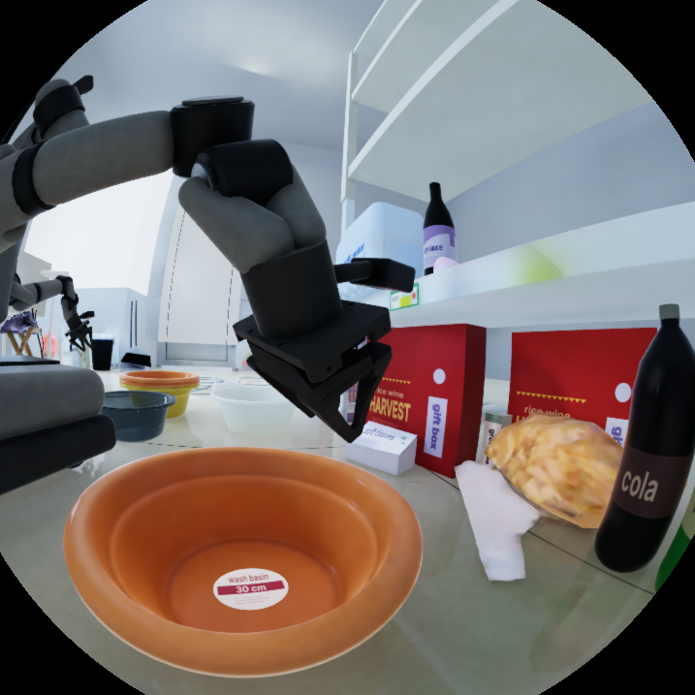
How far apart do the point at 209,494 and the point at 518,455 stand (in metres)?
0.448

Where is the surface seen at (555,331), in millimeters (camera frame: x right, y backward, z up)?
(383, -404, 29)

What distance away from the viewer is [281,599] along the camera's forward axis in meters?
0.180

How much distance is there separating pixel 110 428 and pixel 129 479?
25.6cm

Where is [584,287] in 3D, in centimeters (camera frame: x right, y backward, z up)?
(27.5, -22.9, 6.9)

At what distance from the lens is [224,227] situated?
12.5cm

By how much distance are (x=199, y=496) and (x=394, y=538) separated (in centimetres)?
23.8

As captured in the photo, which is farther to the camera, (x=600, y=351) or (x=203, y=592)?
(x=600, y=351)

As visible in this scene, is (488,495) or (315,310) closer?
(315,310)

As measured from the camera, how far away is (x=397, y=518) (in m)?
0.185

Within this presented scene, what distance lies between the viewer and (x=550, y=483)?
285mm

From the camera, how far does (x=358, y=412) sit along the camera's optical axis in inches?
7.84

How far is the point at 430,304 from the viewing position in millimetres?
450

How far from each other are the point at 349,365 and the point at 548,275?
244 millimetres

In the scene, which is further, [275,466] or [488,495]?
[488,495]

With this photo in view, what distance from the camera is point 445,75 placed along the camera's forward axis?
0.348m

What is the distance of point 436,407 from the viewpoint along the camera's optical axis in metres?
0.535
